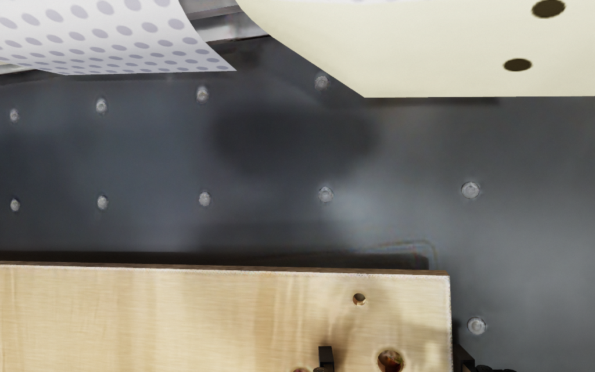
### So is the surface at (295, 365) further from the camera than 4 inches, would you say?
Yes

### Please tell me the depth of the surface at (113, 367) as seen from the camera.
It's 8.6 inches away.

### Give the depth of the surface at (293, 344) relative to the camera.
It's roughly 7.5 inches from the lens.

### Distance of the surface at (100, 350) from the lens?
Looks like 8.7 inches.

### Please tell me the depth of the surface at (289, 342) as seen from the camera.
The camera is 7.6 inches from the surface at (289, 342).

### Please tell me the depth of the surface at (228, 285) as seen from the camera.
The camera is 7.9 inches from the surface at (228, 285).

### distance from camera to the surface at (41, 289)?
I'd estimate 9.2 inches.

